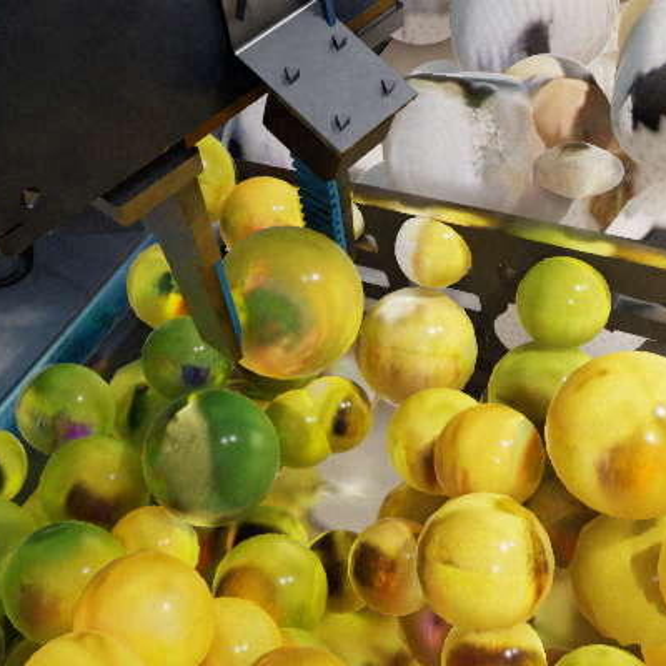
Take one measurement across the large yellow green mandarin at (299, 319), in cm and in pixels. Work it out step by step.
True size ≈ 5.0 cm
Edges: (283, 225), (309, 376)
Size in pixels = sqrt((309 - 283)^2 + (376 - 225)^2) = 153 px
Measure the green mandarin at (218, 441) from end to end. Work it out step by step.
True size ≈ 5.9 cm
Edges: (180, 519), (242, 394)
Size in pixels = sqrt((242 - 180)^2 + (519 - 394)^2) = 140 px
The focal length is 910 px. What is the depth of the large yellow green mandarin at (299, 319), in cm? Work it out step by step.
Depth = focal length * true size / size in pixels = 910 * 5.0 / 153 = 29.7 cm
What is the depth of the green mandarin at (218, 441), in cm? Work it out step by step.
Depth = focal length * true size / size in pixels = 910 * 5.9 / 140 = 38.4 cm
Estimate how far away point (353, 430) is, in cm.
42.1
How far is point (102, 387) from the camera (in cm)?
44.2
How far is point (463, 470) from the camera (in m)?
0.339
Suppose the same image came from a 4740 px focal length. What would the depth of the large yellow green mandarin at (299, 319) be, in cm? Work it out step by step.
Depth = focal length * true size / size in pixels = 4740 * 5.0 / 153 = 154.9 cm
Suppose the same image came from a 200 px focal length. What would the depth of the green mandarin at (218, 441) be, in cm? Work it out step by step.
Depth = focal length * true size / size in pixels = 200 * 5.9 / 140 = 8.4 cm
